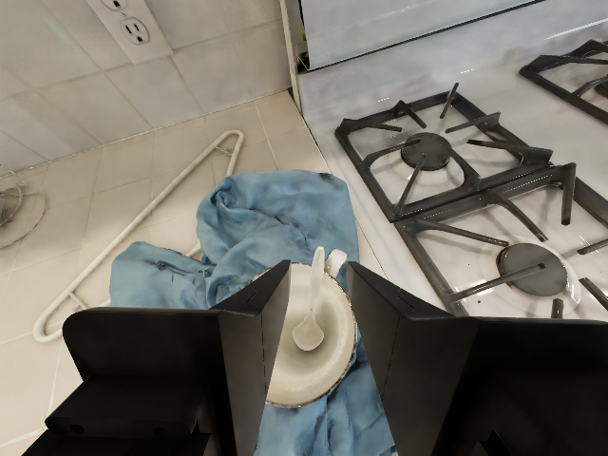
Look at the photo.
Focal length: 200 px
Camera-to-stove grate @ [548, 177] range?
approx. 289 millimetres

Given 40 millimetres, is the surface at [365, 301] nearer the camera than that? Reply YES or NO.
NO

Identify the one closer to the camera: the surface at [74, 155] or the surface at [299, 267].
the surface at [299, 267]

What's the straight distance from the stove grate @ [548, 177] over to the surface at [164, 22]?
approx. 616 millimetres

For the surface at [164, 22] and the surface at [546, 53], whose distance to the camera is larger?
the surface at [546, 53]

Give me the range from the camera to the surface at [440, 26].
approx. 309 millimetres

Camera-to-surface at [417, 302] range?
approx. 64 millimetres

